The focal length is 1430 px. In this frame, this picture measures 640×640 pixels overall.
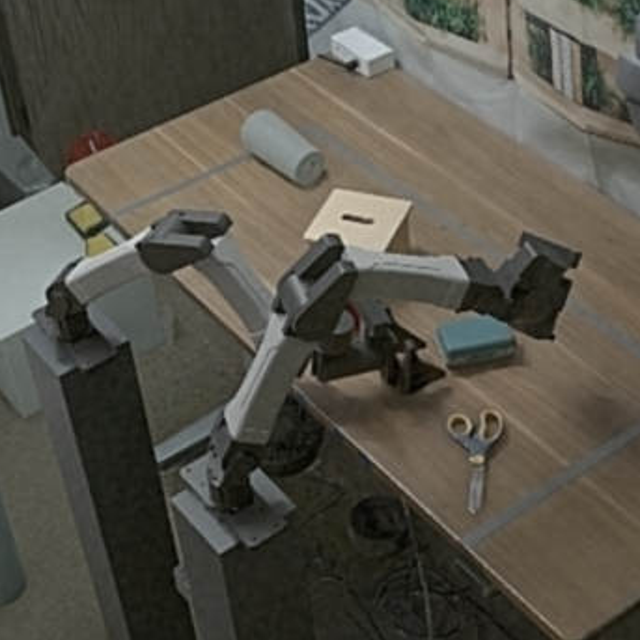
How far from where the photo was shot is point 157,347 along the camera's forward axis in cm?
376.4

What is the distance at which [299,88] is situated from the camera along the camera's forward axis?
3.03m

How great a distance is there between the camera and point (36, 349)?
2.47m

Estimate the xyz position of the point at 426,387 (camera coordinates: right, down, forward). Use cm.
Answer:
(17.1, 10.8, 231.6)

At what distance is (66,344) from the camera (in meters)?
2.45

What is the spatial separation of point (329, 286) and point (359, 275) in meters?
0.05

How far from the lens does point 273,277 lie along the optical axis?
2561 millimetres

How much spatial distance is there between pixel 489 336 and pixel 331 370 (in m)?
0.28

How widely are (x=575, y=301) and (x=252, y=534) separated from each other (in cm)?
72.4

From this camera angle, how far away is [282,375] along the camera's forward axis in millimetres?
2000

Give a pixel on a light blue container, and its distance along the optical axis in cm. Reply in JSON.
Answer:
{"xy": [459, 347], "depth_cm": 231.1}

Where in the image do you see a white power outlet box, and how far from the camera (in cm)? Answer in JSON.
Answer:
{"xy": [346, 47], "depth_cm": 305.8}

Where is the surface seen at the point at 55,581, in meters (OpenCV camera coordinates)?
(-0.592, 0.582, 3.200)

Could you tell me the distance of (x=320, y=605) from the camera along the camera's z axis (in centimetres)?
309.0

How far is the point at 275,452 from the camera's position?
131.31 inches

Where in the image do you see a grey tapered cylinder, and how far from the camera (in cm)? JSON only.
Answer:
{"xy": [297, 155], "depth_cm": 272.3}
